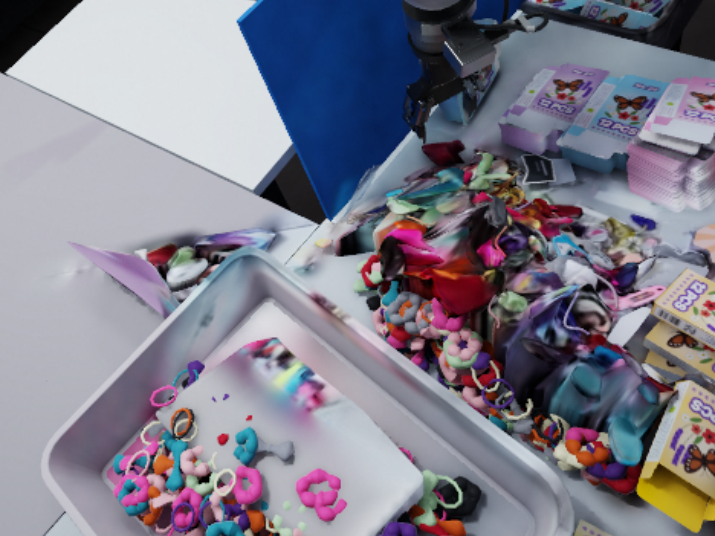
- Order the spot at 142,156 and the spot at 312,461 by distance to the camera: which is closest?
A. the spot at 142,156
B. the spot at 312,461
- B
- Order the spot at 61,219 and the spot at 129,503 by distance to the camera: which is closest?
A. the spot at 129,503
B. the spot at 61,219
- A
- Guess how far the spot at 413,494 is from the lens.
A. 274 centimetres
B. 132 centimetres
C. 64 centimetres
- C
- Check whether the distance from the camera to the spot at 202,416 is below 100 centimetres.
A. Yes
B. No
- A
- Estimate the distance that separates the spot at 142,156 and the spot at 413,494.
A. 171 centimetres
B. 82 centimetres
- B
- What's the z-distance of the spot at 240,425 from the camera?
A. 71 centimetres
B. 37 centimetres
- A
